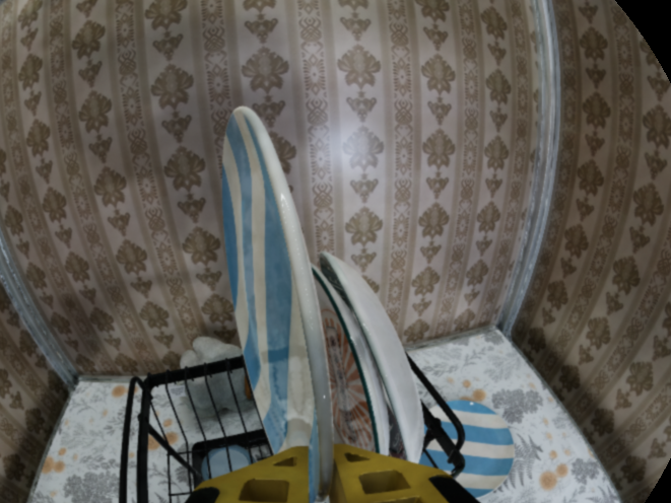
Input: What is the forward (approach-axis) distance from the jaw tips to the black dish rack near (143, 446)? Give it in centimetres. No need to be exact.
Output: About 10 centimetres along the axis.
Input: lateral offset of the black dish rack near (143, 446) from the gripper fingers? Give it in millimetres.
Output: Around 155 millimetres left.
